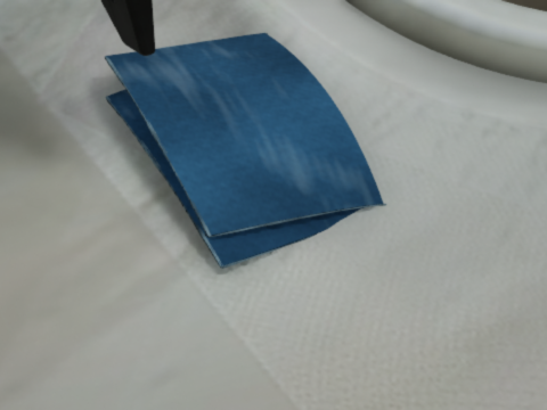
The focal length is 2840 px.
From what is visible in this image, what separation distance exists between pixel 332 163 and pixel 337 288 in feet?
0.130

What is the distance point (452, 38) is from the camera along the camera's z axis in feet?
2.609

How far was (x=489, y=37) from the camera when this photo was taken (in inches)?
31.06

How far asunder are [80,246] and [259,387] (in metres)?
0.066

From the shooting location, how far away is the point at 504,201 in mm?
764

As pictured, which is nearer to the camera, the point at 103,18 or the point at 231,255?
the point at 231,255

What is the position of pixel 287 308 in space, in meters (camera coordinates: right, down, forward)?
(0.004, 0.027, 0.736)

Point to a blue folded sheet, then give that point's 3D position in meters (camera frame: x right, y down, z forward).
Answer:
(250, 113), at (-0.006, -0.025, 0.767)

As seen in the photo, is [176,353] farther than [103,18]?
No

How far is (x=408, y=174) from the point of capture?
30.29 inches

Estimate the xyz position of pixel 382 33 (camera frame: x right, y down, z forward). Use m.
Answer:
(0.031, -0.049, 0.806)

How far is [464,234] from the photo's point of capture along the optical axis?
0.755m

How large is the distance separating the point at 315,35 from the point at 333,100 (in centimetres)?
2.6

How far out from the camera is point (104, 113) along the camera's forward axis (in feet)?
2.562

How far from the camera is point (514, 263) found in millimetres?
749

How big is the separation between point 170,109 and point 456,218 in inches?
3.23

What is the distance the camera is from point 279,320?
73.3 centimetres
